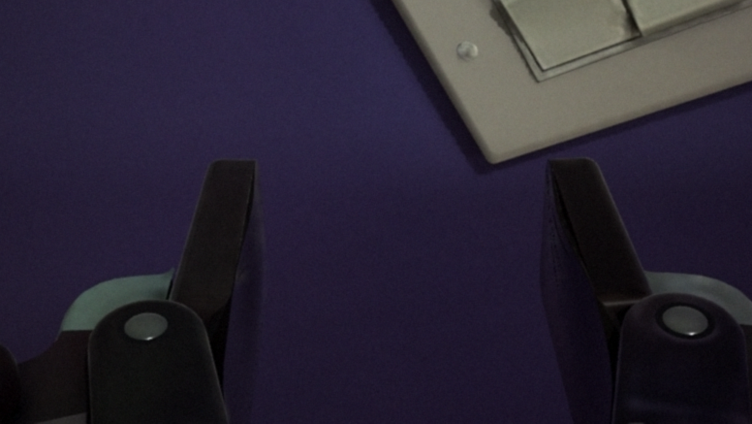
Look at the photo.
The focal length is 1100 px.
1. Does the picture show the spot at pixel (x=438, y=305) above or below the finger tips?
Below
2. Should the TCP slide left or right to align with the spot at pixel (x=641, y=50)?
Right
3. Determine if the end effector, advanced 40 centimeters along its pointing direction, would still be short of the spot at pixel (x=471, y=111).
Nope
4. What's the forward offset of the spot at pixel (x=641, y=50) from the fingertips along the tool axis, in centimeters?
14.9 centimeters
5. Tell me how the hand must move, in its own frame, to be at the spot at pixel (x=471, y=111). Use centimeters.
Right 2.6 centimeters; down 5.6 centimeters; forward 16.7 centimeters
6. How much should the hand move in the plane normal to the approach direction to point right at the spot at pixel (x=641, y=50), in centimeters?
Right 7.1 centimeters; down 3.0 centimeters
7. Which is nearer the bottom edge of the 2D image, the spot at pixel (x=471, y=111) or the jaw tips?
The jaw tips
